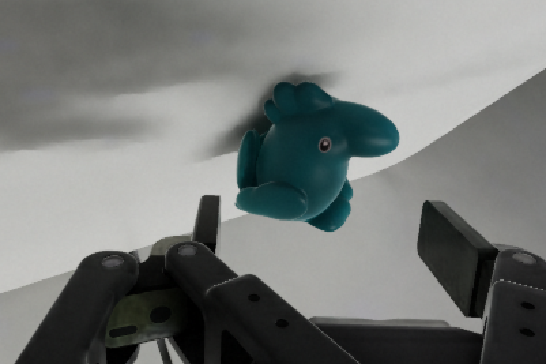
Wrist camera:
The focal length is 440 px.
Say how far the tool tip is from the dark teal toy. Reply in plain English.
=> 2.8 centimetres from the fingertips.
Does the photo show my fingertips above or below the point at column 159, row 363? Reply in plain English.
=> In the photo, the fingertips are above the point at column 159, row 363.
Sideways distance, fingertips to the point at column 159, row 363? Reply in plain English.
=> 8.7 centimetres left, approximately.
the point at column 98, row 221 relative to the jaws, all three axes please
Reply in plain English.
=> The point at column 98, row 221 is 11.1 centimetres left, 4.7 centimetres down and 8.5 centimetres forward.
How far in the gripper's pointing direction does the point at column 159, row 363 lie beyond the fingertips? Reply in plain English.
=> Around 13.0 centimetres forward.
